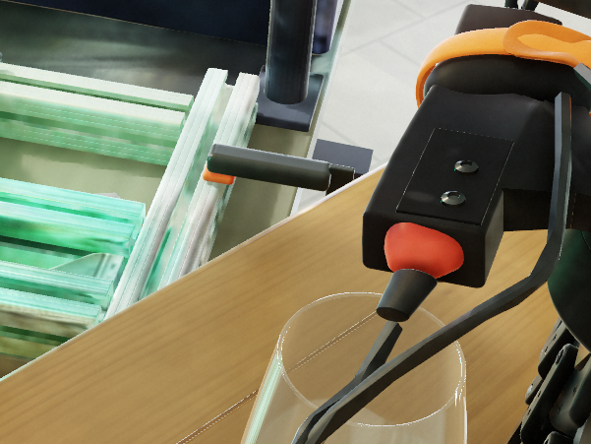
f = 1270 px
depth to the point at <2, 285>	727 mm
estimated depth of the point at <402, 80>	2429 mm
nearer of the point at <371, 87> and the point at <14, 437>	The point at <14, 437>
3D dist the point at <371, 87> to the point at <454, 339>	2090 mm
